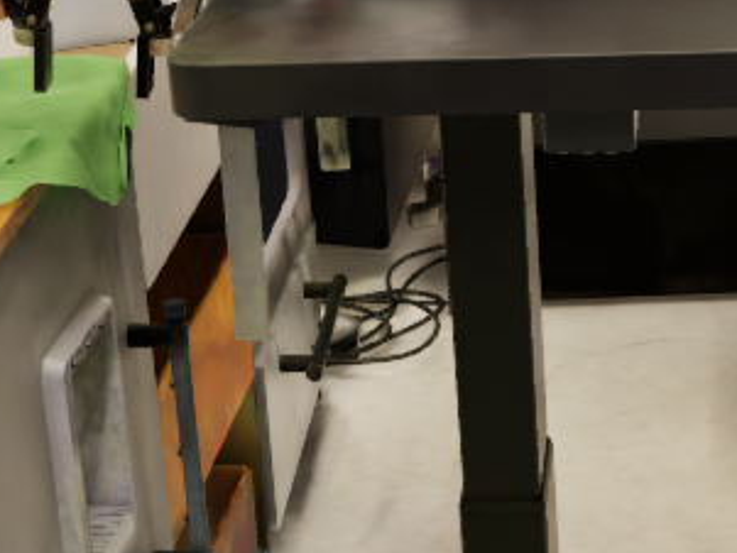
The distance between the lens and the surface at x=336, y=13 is 1.0m.
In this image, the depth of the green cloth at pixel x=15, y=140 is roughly 1.3m.
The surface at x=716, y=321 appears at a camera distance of 2.4m.
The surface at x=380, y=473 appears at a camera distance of 2.1m.
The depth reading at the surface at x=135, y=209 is 1.5m.
